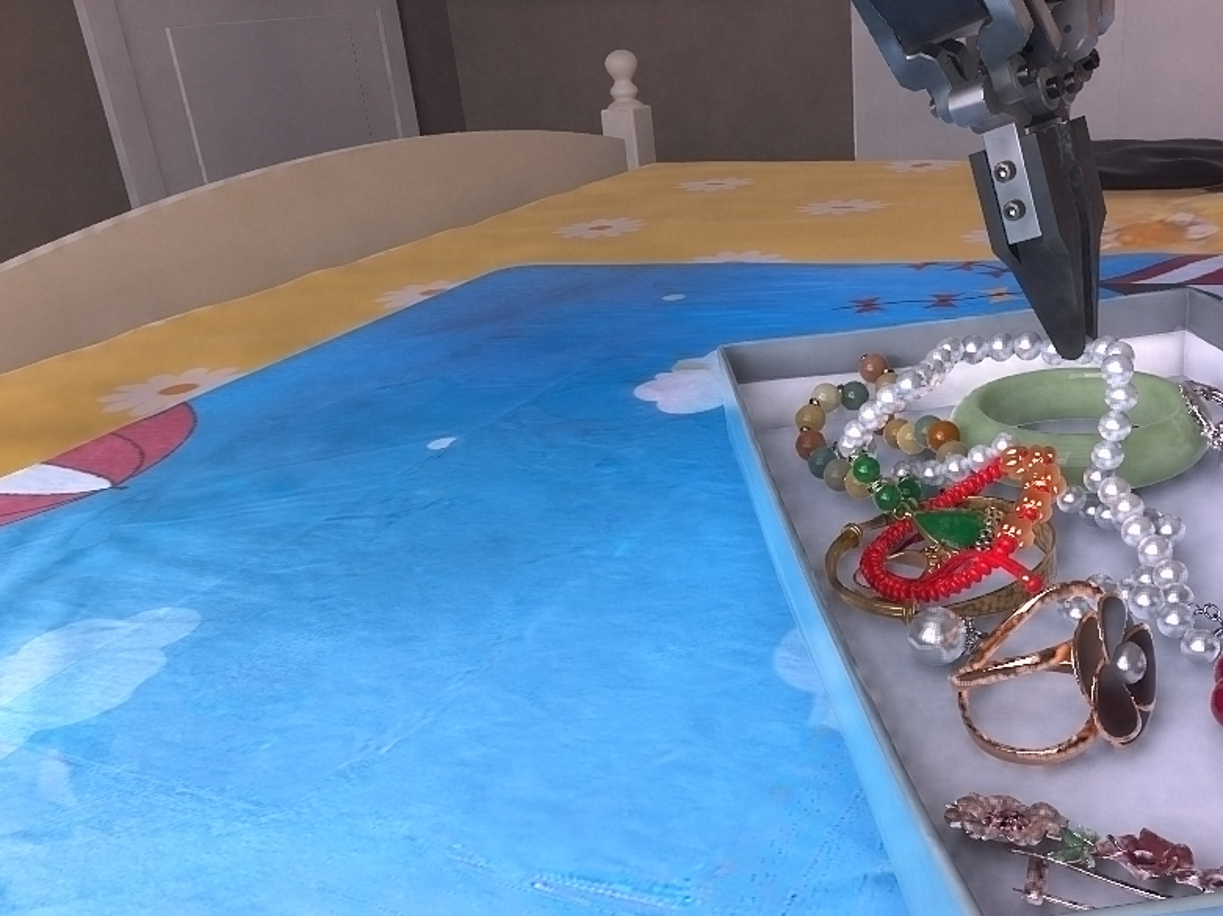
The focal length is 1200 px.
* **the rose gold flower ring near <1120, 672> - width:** 41 mm
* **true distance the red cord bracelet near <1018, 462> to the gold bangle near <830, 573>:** 62 mm
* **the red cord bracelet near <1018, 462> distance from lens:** 329 mm
